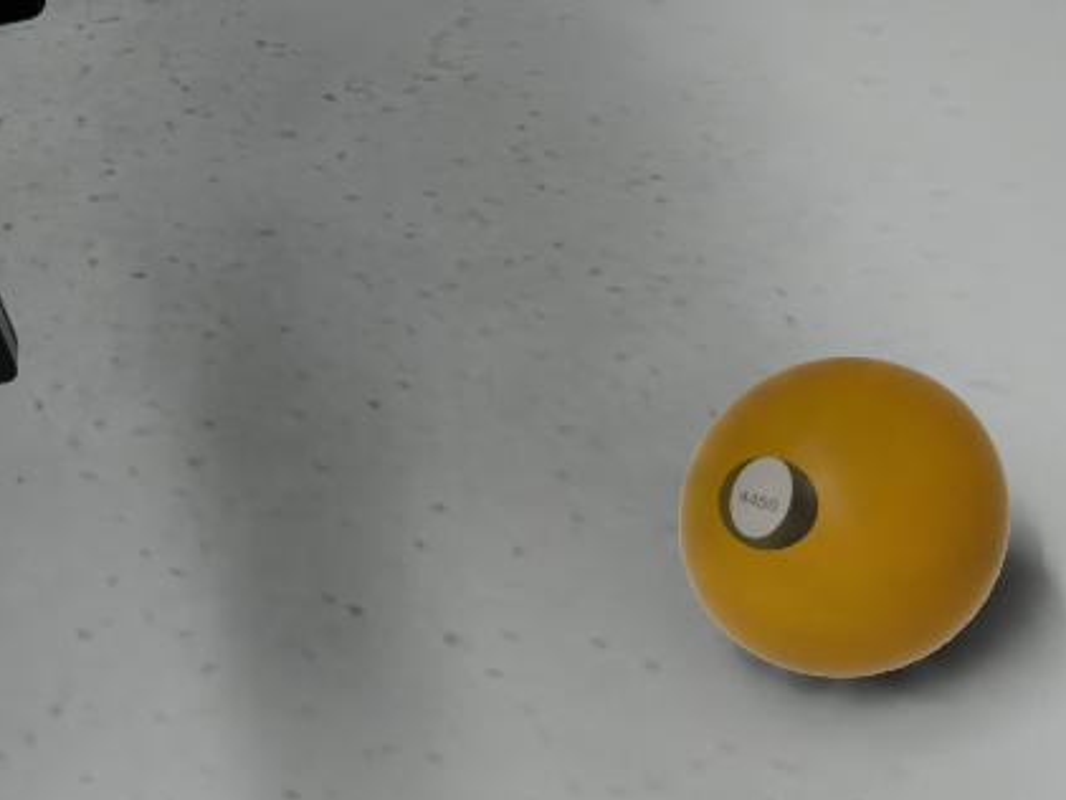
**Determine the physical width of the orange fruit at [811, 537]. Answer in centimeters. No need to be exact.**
6 centimeters

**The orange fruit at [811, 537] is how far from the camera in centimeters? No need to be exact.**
72 centimeters

